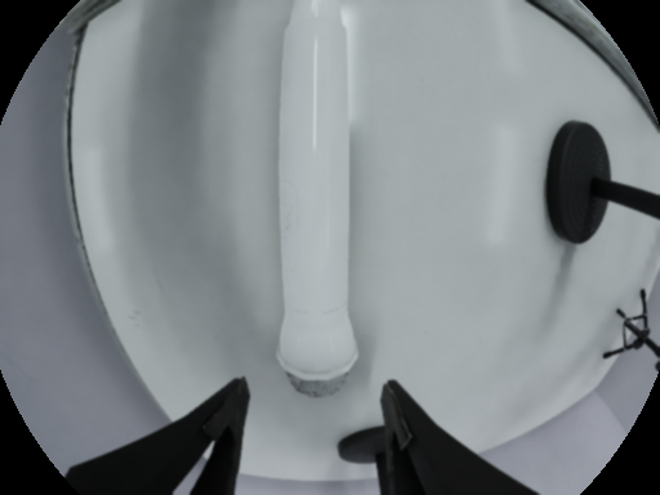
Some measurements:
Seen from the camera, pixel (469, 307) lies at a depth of 0.167m.
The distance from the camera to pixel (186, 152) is 0.123m.
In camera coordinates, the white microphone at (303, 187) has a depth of 0.098m.
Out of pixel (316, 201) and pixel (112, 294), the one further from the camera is pixel (112, 294).
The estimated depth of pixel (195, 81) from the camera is 0.107m.
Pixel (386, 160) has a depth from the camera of 0.129m.
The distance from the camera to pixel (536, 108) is 0.112m.
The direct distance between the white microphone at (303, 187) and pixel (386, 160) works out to 0.058m.
